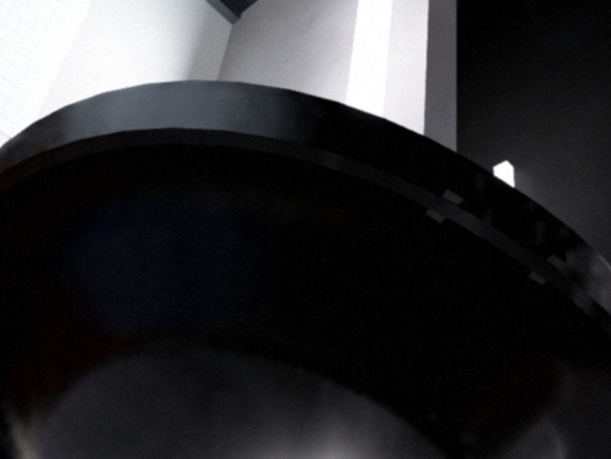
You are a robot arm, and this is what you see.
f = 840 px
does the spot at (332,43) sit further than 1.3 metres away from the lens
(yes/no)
no
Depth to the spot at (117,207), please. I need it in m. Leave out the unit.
0.058
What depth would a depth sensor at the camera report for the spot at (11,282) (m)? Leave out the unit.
0.065
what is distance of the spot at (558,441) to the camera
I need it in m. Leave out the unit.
0.066
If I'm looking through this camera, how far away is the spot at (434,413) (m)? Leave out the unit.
0.058
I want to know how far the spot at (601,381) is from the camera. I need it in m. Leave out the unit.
0.063
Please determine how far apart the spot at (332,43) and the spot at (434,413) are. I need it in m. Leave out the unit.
0.548
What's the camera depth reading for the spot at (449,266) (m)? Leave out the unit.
0.057
